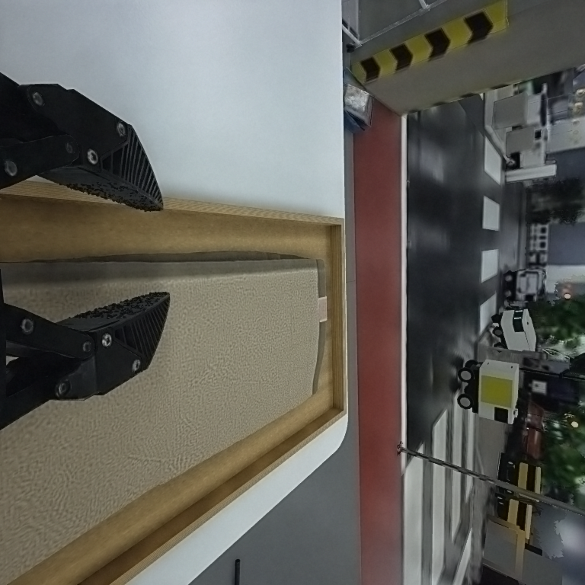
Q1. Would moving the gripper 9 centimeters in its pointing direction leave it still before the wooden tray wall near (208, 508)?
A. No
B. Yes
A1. A

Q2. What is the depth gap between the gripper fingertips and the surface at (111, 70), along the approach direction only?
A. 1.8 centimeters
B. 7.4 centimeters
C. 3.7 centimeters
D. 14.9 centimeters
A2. C

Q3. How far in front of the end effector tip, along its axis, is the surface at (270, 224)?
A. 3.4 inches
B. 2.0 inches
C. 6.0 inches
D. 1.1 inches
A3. C

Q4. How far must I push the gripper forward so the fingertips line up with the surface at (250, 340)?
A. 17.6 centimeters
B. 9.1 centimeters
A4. B

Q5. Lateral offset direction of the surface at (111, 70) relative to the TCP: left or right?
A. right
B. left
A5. B

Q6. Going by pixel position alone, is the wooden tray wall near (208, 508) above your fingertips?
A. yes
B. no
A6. B

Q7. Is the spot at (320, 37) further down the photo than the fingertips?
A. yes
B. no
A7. B

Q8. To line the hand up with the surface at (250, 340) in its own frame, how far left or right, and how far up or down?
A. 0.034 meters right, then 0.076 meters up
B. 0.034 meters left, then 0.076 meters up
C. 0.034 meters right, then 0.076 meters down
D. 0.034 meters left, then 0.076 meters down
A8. C

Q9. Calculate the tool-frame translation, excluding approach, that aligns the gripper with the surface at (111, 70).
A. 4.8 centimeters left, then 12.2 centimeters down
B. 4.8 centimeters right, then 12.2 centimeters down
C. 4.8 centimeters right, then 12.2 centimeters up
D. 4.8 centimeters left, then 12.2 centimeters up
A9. D

